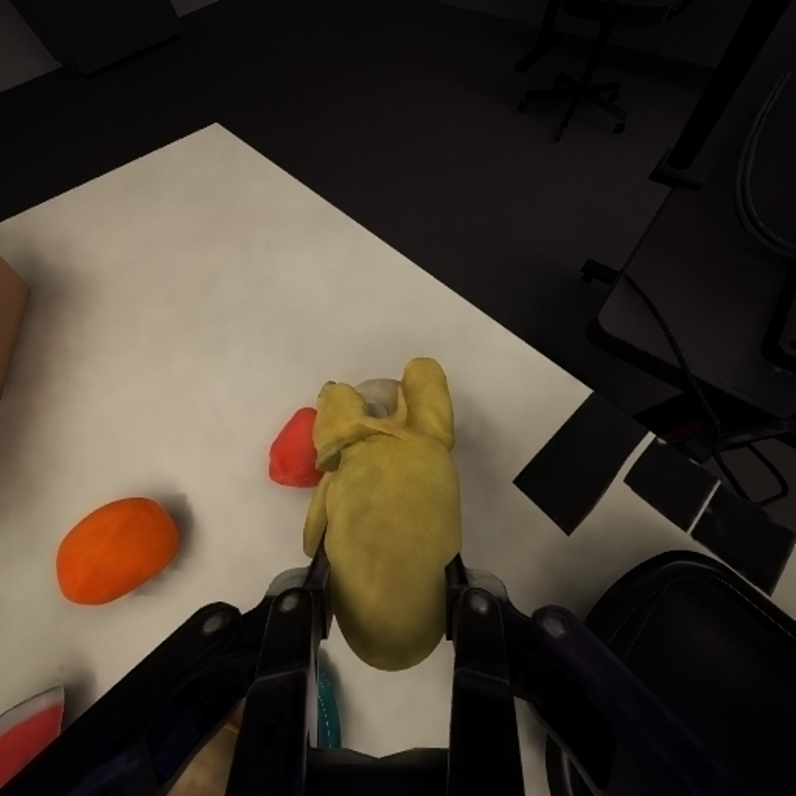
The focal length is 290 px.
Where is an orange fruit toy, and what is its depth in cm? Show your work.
Pixel: (118, 537)
Edges: (89, 514), (137, 587)
Apparent span = sqrt((137 - 89)^2 + (587 - 514)^2) = 87 px
Actual span: about 5.3 cm
Depth = focal length * actual span / apparent span = 290 * 5.3 / 87 = 17.7 cm
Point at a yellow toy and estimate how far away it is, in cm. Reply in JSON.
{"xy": [404, 513], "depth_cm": 9.9}
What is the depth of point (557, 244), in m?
1.38
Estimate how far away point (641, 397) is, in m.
1.07
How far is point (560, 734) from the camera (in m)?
0.07
